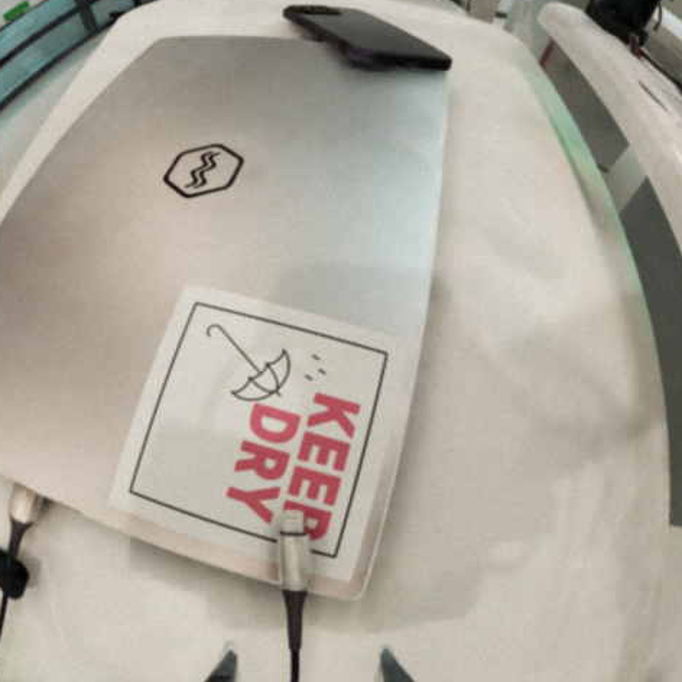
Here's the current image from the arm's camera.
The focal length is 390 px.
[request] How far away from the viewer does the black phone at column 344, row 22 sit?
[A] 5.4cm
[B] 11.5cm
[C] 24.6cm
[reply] [C] 24.6cm
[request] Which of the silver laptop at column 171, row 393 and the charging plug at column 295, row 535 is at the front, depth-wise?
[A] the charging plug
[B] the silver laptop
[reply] [A] the charging plug
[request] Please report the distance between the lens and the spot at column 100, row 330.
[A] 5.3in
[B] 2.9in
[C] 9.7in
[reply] [A] 5.3in
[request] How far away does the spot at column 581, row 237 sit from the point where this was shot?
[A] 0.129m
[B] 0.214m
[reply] [B] 0.214m
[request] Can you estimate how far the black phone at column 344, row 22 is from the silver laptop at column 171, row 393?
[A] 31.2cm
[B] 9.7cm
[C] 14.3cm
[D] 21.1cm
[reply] [A] 31.2cm
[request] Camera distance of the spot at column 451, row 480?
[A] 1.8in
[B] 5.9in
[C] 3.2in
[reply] [B] 5.9in
